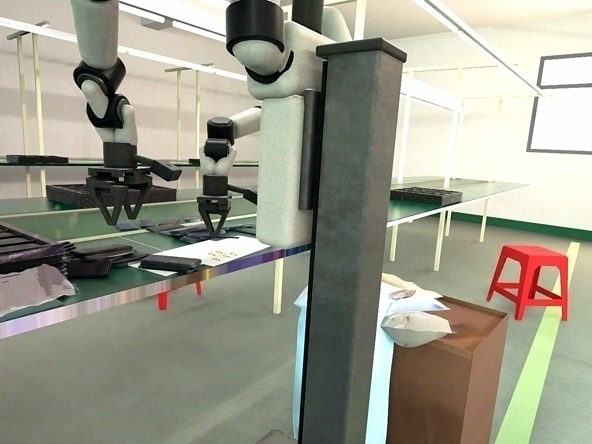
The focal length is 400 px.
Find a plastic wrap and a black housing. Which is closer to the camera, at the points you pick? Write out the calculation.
Plastic wrap: at (49, 287), depth ≈ 65.8 cm
Black housing: at (158, 261), depth ≈ 84.9 cm
Comparison: 65.8 < 84.9
Answer: plastic wrap
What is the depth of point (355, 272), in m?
0.710
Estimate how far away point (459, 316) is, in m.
1.398
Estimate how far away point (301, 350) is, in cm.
121.9
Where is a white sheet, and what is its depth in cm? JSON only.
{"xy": [244, 243], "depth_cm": 112.3}
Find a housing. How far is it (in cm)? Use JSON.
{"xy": [77, 252], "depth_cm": 81.8}
